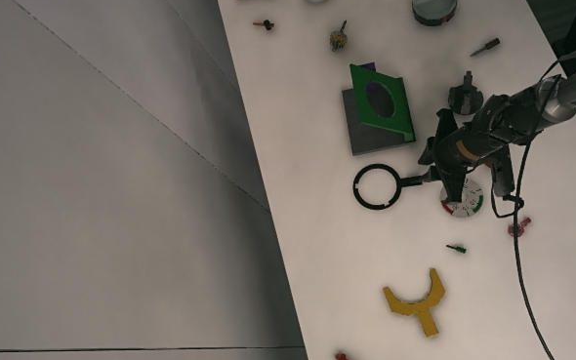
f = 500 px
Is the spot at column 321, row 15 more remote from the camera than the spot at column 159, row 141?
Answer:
yep
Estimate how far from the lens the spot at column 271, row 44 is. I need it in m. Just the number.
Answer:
1.120
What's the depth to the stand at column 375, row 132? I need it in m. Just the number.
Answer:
0.982
